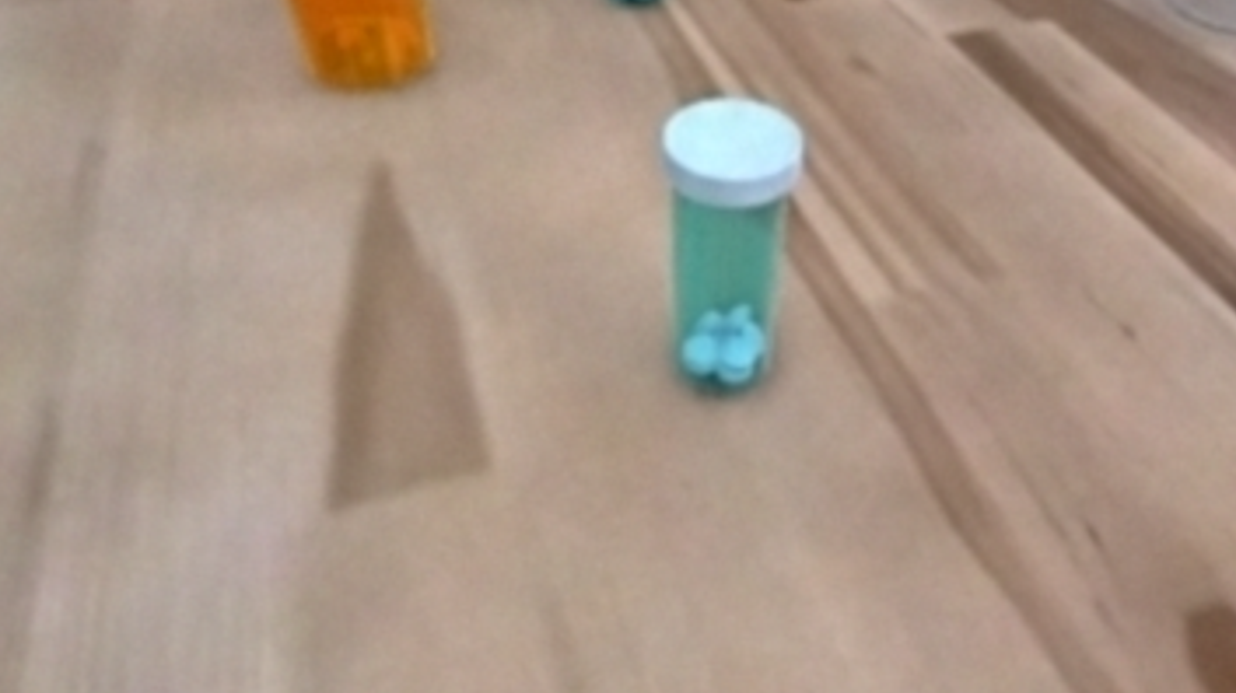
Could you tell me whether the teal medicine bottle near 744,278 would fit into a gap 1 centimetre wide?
no

